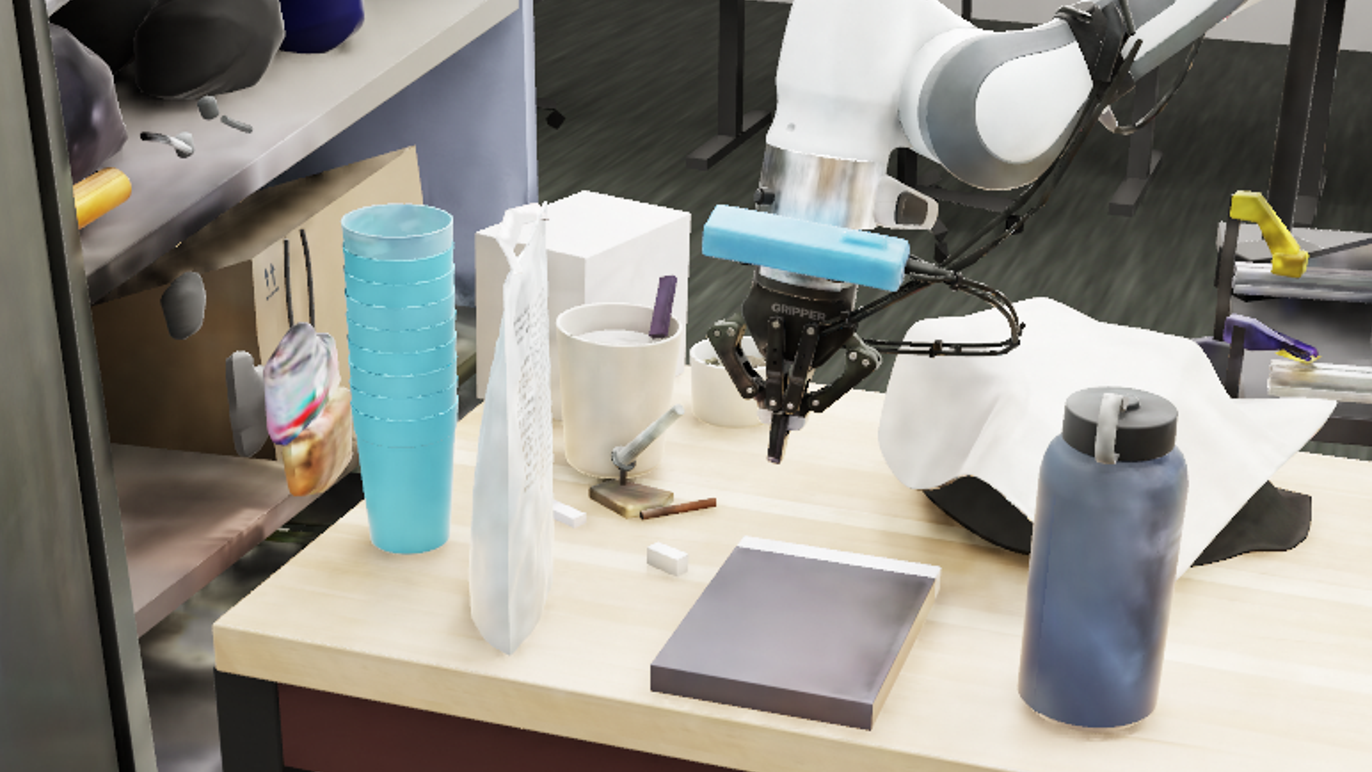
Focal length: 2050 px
Q1. How far are the pouch at (x=510, y=426) and the blue cup at (x=372, y=313) from each other?
A1. They're about 0.6 ft apart.

Q2. How far are the dark water bottle at (x=1081, y=582) and the dark flat box at (x=731, y=646) from each other?
A2. They're about 0.8 ft apart.

Q3. Before the grasp: does the dark water bottle fit within a 0.6 ft grip aperture? Reply YES or NO.
A3. YES

